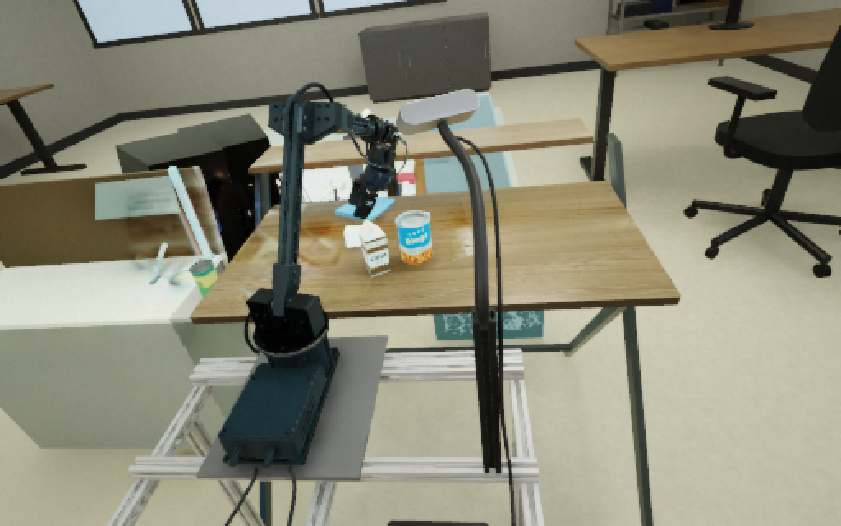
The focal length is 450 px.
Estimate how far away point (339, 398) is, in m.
0.604
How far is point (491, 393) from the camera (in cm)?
42.4
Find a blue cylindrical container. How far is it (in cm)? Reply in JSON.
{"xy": [413, 227], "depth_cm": 81.1}
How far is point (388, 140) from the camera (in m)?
0.829
